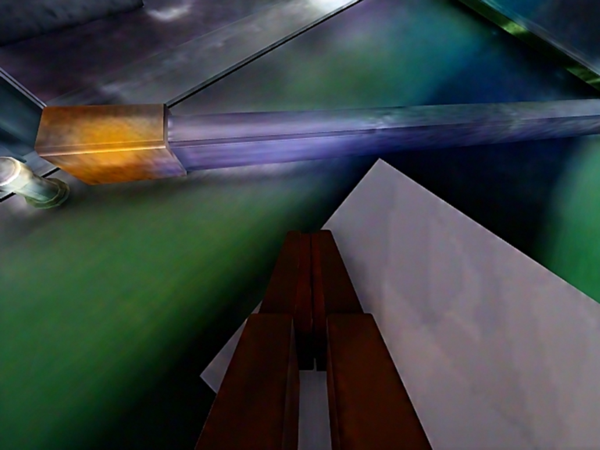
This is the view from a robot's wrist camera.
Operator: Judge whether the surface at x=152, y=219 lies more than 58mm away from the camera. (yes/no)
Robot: yes
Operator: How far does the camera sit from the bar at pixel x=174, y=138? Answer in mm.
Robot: 103mm
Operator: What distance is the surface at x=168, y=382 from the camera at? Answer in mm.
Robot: 90mm
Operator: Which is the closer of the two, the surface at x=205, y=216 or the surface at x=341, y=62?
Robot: the surface at x=205, y=216
